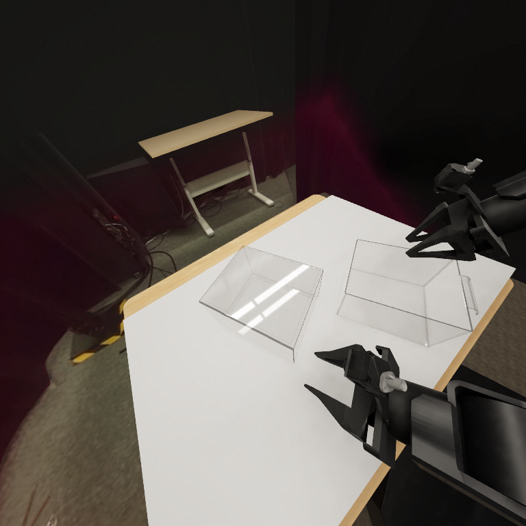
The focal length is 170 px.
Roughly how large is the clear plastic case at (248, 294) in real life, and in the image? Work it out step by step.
Real size ≈ 22.2 cm
Opposite edges: (213, 282), (310, 317)
Size in the image = sqrt((310 - 213)^2 + (317 - 282)^2) = 103 px
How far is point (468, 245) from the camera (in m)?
0.245
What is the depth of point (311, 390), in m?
0.231
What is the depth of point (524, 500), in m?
0.107
